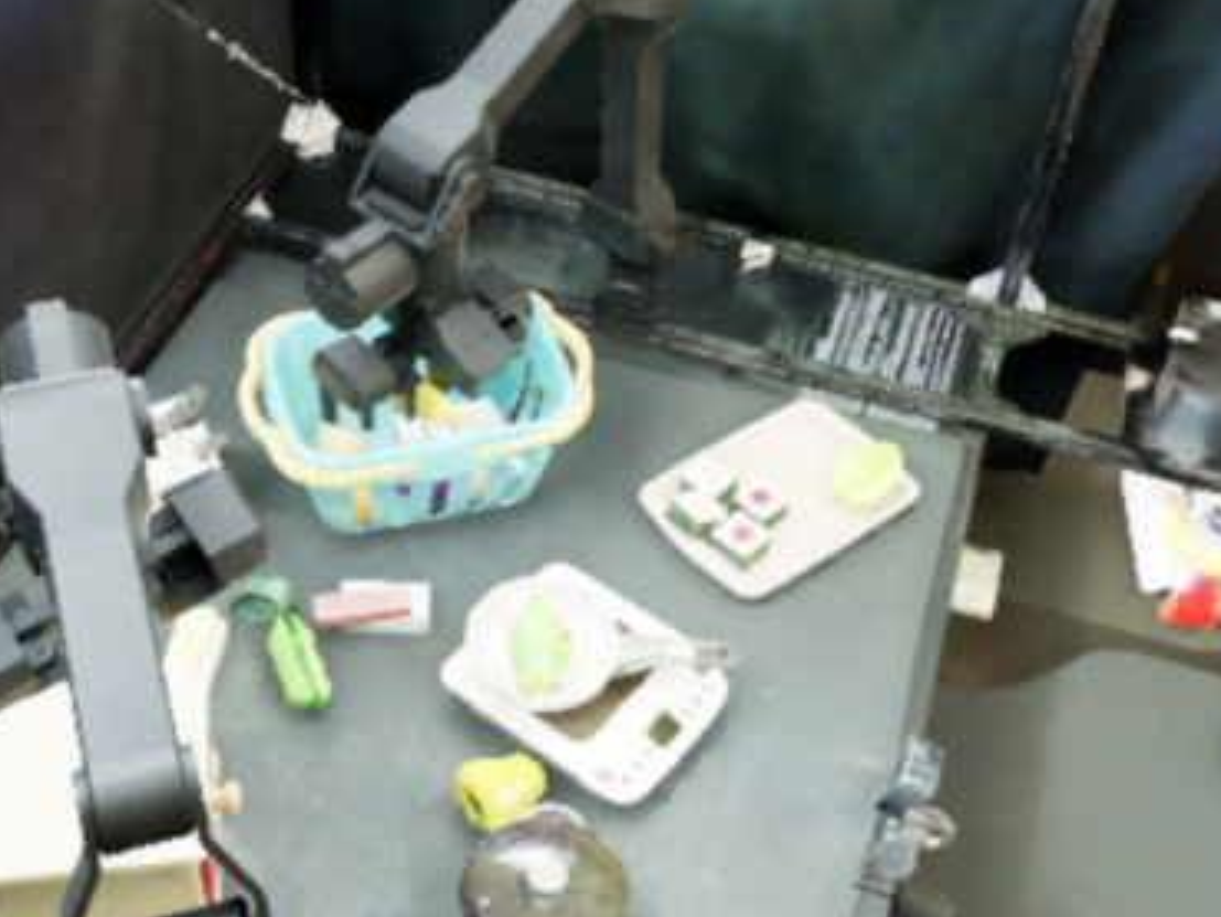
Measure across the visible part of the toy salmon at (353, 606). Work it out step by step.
True size ≈ 7.5 cm
Edges: (315, 612), (410, 599)
Size in the image = sqrt((410 - 315)^2 + (612 - 599)^2) = 96 px
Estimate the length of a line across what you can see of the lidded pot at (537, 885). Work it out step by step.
True size ≈ 11.3 cm
Edges: (460, 893), (632, 893)
Size in the image = 632 - 460 = 172 px
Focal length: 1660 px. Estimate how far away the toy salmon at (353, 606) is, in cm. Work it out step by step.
Depth = focal length * true size / size in the image = 1660 * 7.5 / 96 = 129.7 cm
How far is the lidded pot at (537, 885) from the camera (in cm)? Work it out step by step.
Depth = focal length * true size / size in the image = 1660 * 11.3 / 172 = 109.1 cm
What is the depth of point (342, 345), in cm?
128.1
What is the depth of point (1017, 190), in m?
1.595
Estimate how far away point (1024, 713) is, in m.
1.580
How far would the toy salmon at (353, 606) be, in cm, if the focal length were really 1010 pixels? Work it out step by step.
Depth = focal length * true size / size in the image = 1010 * 7.5 / 96 = 78.9 cm
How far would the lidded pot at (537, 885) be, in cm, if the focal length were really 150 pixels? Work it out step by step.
Depth = focal length * true size / size in the image = 150 * 11.3 / 172 = 9.9 cm
